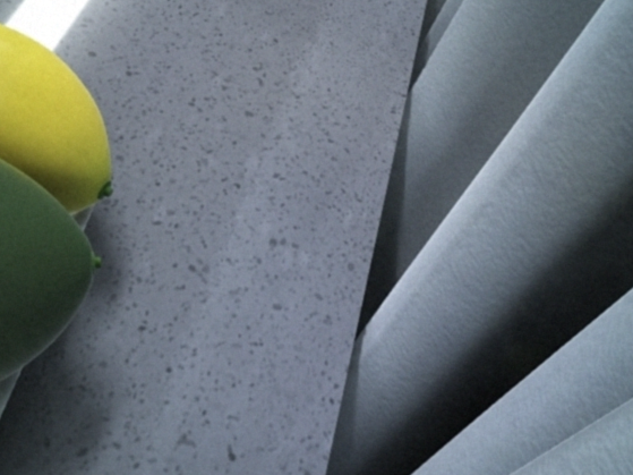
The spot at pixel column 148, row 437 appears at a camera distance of 24.9 cm.
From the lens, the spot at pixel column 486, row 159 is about 36.5 cm away.
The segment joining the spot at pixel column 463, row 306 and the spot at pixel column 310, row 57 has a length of 16.7 cm.
